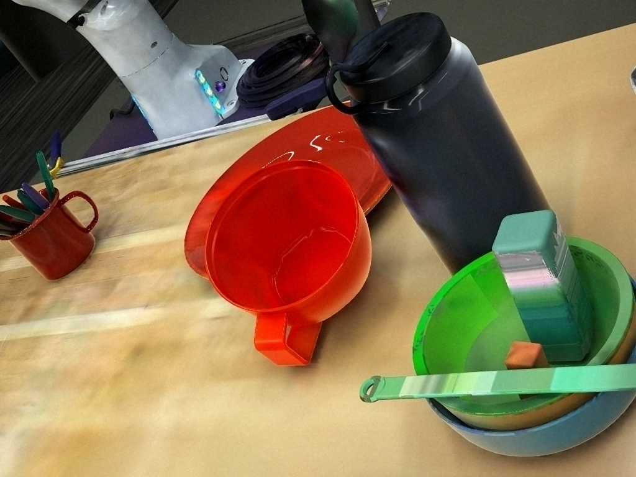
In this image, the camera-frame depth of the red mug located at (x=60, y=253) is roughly 1092 mm.
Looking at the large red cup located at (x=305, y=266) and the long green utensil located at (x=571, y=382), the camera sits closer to the long green utensil.
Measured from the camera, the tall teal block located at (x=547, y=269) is 541 mm away.
